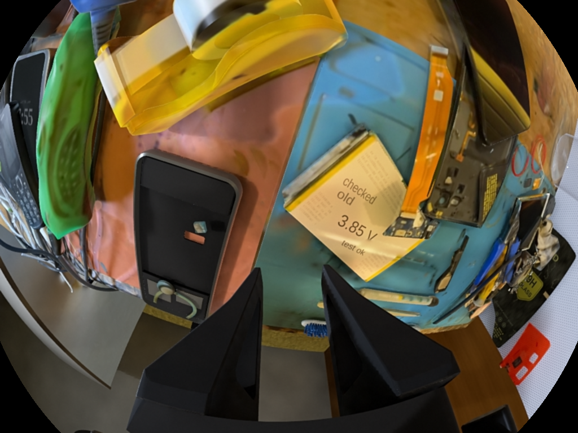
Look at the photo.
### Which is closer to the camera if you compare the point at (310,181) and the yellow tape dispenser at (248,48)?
yellow tape dispenser at (248,48)

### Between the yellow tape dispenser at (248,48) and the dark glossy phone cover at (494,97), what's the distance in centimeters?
15.0

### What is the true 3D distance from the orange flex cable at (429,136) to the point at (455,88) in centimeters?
3.9

